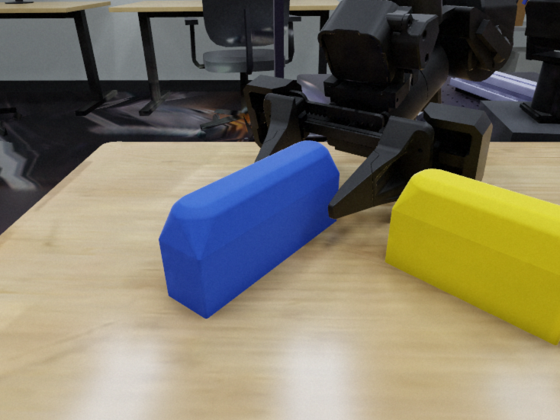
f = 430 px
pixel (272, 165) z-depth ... 250 mm
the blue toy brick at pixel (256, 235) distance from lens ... 236 mm
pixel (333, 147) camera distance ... 440 mm
